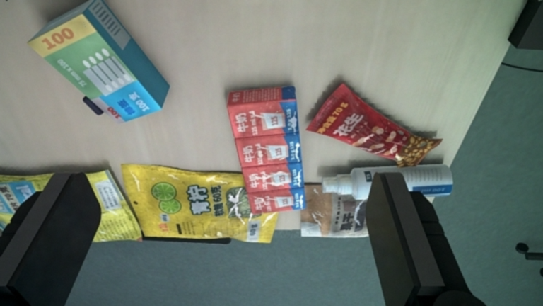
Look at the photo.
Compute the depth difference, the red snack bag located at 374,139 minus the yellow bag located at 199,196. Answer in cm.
-9.4cm
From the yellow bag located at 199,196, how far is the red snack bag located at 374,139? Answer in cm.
26.7cm
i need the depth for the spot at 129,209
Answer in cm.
57.1cm
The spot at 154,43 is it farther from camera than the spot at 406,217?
yes
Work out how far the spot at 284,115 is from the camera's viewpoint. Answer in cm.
42.9cm
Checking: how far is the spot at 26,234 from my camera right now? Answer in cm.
8.8cm
